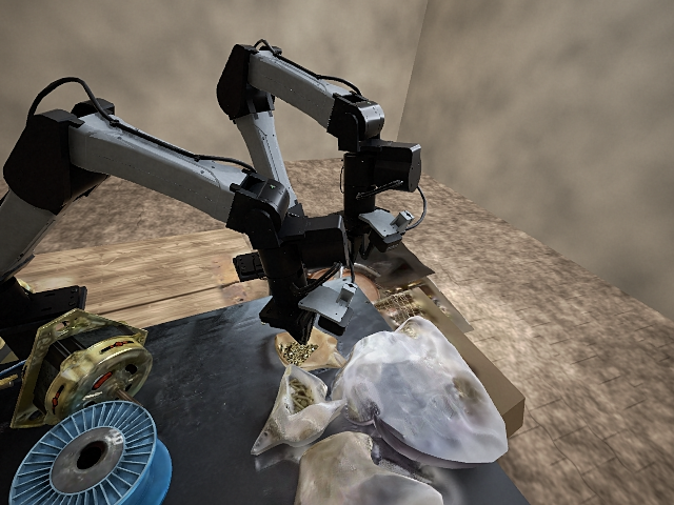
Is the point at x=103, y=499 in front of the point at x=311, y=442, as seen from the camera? yes
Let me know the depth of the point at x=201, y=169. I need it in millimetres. approximately 364 millimetres
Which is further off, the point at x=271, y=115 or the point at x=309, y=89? the point at x=271, y=115
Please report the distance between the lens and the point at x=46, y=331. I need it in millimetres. approximately 377 millimetres
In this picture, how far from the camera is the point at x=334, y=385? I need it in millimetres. approximately 499 millimetres
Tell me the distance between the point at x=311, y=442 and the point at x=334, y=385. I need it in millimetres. approximately 88 millimetres
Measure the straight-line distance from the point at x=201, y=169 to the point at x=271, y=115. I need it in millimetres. approximately 306 millimetres
